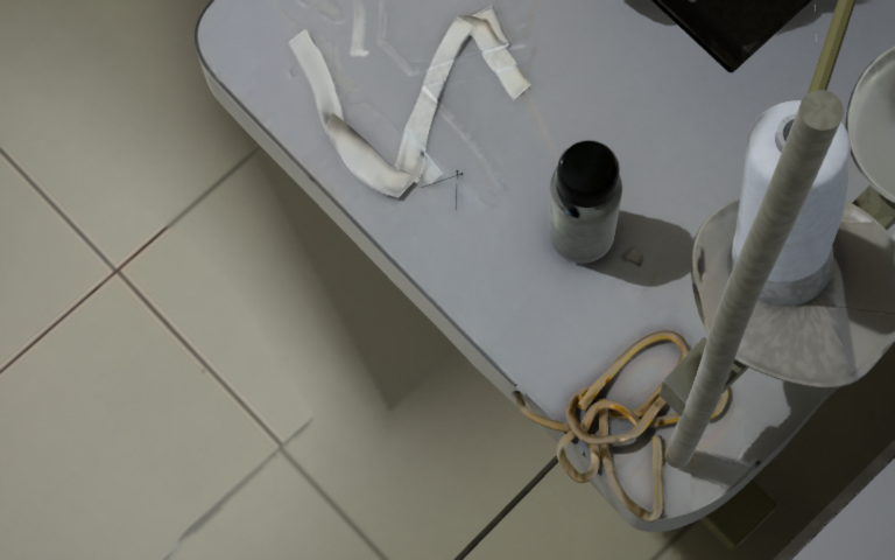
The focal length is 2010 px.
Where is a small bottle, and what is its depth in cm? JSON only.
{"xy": [584, 246], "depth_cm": 130.9}
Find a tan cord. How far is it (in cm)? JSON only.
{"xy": [586, 394], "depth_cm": 130.7}
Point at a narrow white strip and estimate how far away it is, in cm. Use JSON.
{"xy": [404, 172], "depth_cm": 136.8}
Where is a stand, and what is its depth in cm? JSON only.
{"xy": [830, 334], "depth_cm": 118.9}
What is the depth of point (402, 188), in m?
1.360
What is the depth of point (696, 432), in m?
1.205
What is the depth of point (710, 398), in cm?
112.8
